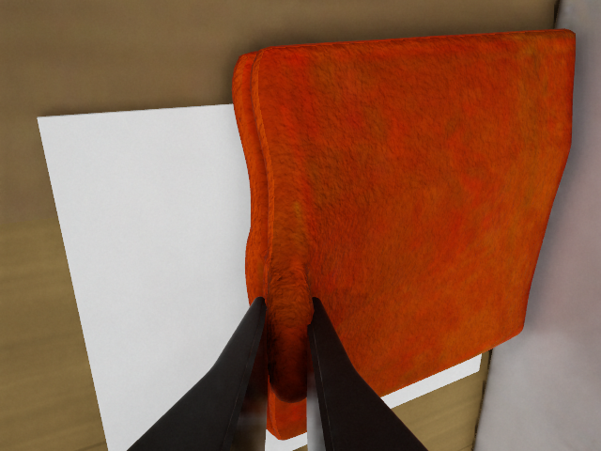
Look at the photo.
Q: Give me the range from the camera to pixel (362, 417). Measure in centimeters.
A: Pixel (362, 417) sits about 6.4 cm away.
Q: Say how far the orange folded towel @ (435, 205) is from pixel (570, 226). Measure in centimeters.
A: Close to 6.1 cm.
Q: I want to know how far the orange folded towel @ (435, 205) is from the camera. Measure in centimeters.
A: The orange folded towel @ (435, 205) sits about 12.4 cm away.
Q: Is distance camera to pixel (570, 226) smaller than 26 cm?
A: yep
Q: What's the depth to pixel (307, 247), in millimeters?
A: That's 97 mm.
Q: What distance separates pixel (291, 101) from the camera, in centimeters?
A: Around 9.8 cm.
